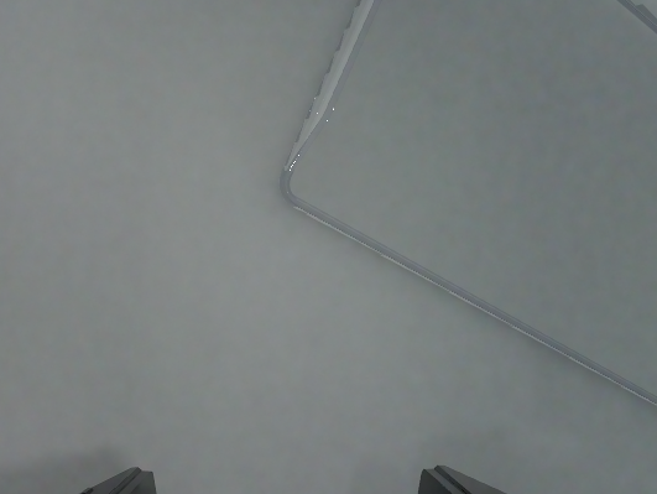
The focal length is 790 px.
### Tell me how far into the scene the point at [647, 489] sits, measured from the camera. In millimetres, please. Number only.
258

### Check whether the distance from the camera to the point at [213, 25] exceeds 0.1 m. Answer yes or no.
Yes.

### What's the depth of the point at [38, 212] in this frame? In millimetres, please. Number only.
168

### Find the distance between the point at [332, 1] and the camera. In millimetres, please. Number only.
199

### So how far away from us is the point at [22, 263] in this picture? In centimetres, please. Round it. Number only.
17

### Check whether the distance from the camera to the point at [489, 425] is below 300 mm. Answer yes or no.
Yes.

